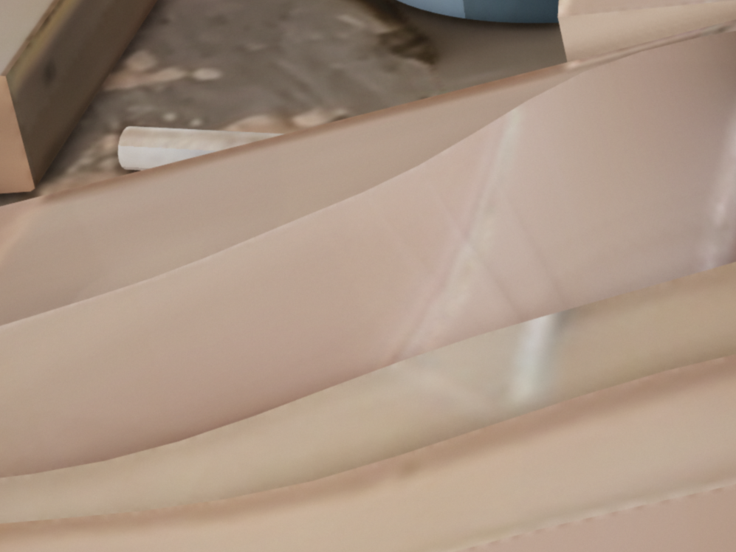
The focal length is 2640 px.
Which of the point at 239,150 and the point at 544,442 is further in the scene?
the point at 239,150

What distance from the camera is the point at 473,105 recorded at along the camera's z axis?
0.527 meters

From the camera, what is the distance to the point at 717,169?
0.444 metres

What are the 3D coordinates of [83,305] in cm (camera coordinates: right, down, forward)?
(-4.9, 0.5, 45.6)

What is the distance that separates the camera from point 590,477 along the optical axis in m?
0.330

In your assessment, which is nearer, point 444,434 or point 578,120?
point 444,434

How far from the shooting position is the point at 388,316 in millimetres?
430

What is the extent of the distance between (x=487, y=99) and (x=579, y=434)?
200 millimetres

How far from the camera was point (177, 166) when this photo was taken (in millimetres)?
553

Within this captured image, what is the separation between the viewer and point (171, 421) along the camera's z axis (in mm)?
420

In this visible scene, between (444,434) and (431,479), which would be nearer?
(431,479)

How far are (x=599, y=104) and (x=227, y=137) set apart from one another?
6.98 inches

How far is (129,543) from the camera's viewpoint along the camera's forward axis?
0.333m

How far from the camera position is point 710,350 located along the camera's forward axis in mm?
381

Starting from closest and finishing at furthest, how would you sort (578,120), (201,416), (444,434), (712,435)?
(712,435) < (444,434) < (201,416) < (578,120)

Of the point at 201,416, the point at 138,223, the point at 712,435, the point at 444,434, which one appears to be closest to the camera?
the point at 712,435

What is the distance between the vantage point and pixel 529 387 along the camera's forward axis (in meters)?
0.381

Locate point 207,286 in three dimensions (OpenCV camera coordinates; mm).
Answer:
(-27, 2, 449)

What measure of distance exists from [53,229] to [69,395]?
0.113 meters

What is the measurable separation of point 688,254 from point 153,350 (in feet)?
0.295

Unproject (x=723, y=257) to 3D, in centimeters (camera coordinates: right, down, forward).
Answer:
(5.8, -0.3, 43.2)

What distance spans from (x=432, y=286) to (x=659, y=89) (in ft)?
0.187
